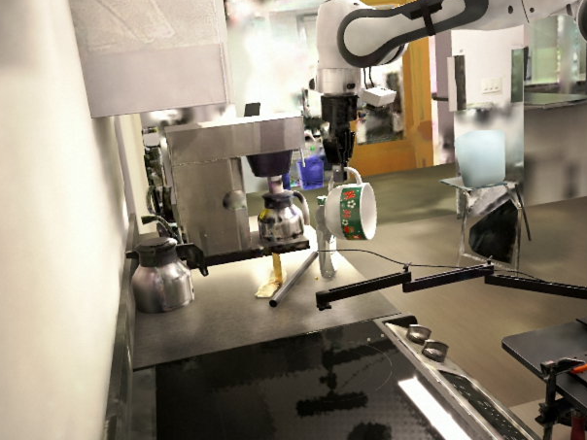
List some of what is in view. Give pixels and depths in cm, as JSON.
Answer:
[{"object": "crumpled yellowish strip", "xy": [277, 270], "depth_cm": 160.7}, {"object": "stove knob", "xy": [433, 347], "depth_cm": 120.1}, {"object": "steel coffee carafe", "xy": [158, 270], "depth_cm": 153.4}]

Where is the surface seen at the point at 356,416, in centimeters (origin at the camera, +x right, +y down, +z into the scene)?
(11.1, 34.6, 101.0)

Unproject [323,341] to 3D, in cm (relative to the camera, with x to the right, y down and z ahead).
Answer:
(6.7, 27.4, 129.2)

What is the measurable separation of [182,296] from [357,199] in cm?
64.2

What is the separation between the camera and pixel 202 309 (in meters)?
1.535

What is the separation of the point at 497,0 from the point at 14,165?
76.3 centimetres

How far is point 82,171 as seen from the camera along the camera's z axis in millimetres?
1161

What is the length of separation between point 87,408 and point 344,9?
0.811 m

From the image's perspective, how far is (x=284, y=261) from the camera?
1.838 metres

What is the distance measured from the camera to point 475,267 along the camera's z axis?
4.724 ft

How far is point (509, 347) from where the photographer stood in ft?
4.117

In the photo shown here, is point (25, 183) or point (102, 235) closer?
point (25, 183)

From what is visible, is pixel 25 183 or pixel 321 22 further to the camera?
pixel 321 22

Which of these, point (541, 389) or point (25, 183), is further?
point (541, 389)

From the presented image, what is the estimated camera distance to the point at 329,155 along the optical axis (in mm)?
1143

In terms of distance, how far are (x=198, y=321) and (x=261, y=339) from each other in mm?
213

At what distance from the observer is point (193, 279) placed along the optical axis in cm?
176.8

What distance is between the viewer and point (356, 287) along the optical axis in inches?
52.72
